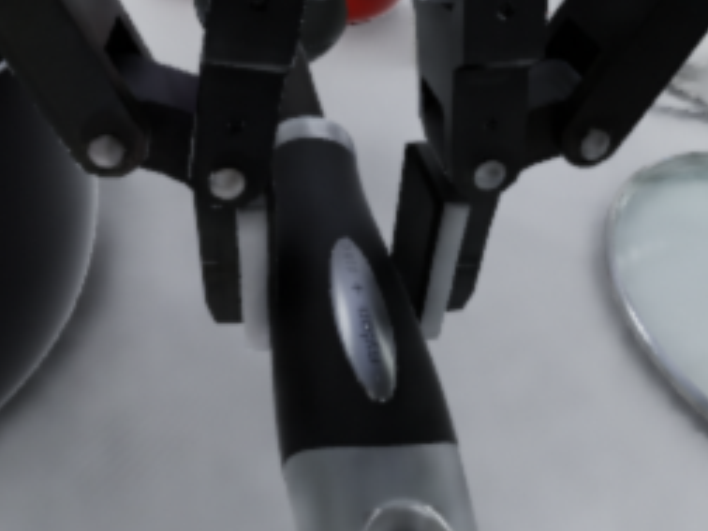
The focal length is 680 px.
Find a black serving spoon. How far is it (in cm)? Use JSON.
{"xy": [397, 512], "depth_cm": 9.0}
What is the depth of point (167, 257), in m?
0.26
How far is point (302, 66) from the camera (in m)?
0.22
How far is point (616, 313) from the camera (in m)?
0.26
